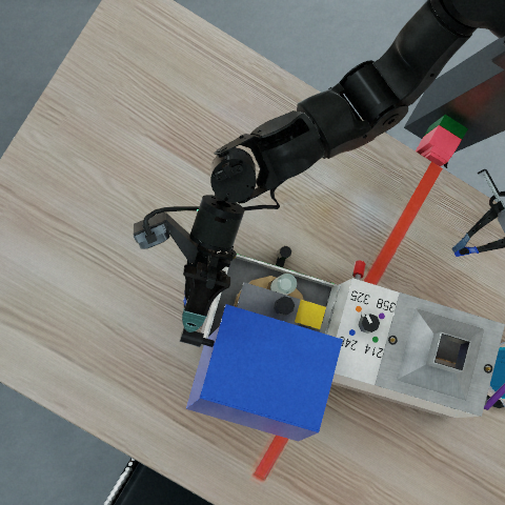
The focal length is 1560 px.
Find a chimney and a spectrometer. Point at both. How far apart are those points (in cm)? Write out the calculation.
Chimney: pixel (417, 318), depth ≈ 216.9 cm
Spectrometer: pixel (262, 343), depth ≈ 206.2 cm
Gap in the image plane ≈ 21.1 cm
Depth gap = 216.9 − 206.2 = 10.7 cm
Total distance = √(gap in the image plane² + depth gap²) = √(21.1² + 10.7²) = 23.7 cm
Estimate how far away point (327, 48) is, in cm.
314.0
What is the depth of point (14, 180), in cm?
225.4
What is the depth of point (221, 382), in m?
2.039
